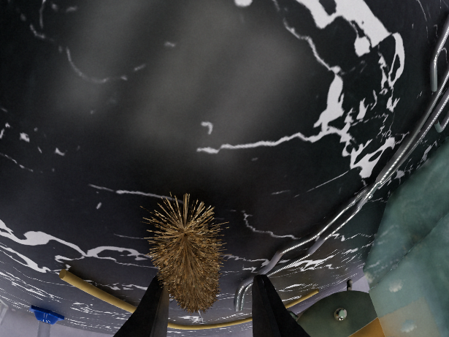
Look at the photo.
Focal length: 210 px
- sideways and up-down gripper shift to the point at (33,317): 13.5 in to the left, 10.8 in down
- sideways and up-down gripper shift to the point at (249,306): 2.0 in to the right, 5.2 in down
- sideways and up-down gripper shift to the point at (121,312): 3.5 in to the left, 3.9 in down
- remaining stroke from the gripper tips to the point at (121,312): 1.6 in
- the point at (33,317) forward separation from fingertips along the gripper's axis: 2.6 in
